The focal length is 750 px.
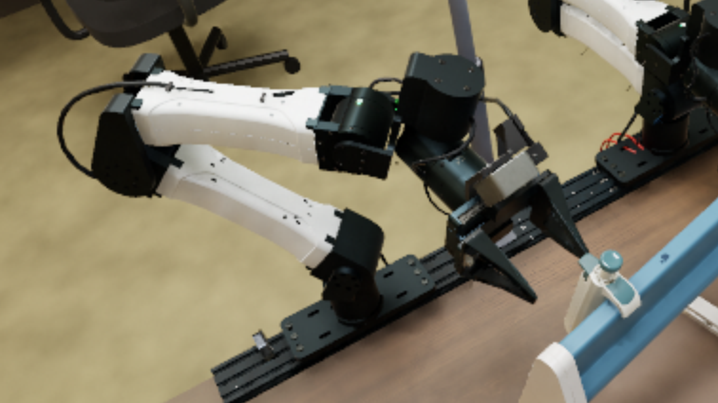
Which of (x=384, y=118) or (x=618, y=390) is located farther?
(x=618, y=390)

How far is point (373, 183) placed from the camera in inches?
88.17

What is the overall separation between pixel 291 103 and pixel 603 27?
530mm

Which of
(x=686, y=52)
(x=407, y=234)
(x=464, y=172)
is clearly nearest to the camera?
(x=464, y=172)

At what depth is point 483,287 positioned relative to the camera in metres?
0.986

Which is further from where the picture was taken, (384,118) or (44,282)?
(44,282)

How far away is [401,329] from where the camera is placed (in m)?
0.973

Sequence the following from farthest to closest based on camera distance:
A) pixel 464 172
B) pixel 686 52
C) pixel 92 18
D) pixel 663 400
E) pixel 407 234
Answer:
pixel 92 18 → pixel 407 234 → pixel 686 52 → pixel 663 400 → pixel 464 172

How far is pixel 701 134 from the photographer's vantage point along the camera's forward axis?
1033 mm

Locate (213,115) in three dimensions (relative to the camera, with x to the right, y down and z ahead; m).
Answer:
(-0.137, -0.082, 0.738)

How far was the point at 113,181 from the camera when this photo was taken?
816 millimetres

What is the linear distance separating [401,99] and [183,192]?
0.288 metres

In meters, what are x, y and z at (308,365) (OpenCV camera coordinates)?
(-0.063, 0.210, 0.964)

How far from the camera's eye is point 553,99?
7.579 feet

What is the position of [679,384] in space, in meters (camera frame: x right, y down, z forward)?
(0.370, 0.212, 0.827)

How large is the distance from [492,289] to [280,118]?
1.343ft

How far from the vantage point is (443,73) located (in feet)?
2.177

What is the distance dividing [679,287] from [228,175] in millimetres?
480

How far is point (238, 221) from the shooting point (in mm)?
860

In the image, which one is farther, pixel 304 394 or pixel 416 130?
pixel 304 394

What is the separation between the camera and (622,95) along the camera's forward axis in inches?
88.65

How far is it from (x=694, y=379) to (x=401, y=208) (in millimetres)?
1356

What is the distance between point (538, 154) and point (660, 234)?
1.426ft
